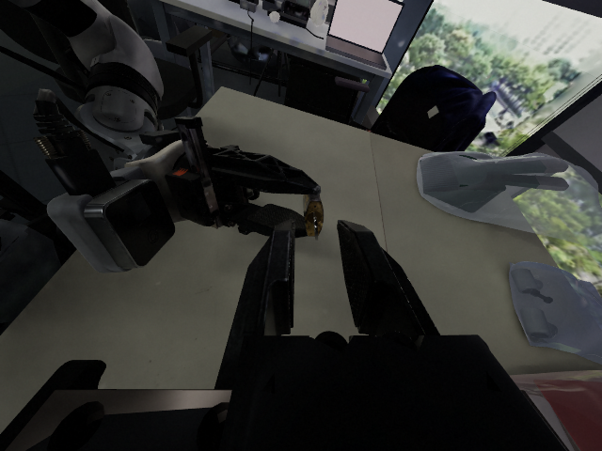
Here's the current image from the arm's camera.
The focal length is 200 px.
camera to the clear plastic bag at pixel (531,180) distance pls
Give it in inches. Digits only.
15.1
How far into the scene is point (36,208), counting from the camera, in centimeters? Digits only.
84.4
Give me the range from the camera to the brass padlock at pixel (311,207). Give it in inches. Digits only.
4.5
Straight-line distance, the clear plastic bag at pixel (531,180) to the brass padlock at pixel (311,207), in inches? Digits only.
20.3
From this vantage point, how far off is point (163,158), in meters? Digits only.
0.142
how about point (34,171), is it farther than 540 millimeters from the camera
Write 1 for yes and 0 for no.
1
